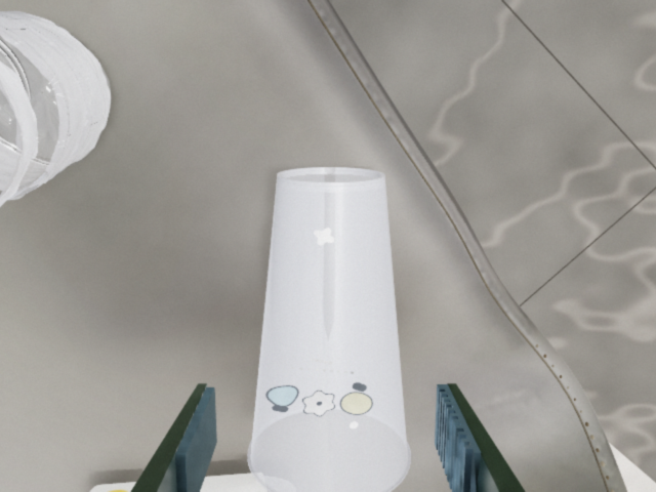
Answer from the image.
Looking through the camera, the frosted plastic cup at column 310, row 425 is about 255 millimetres away.
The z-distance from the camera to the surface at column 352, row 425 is 255 millimetres.
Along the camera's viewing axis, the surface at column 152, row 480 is 152 millimetres out.
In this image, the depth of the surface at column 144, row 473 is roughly 156 millimetres.
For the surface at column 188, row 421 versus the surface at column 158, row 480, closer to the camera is the surface at column 158, row 480.
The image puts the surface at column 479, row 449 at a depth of 168 millimetres.
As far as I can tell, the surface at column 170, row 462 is 161 millimetres from the camera.
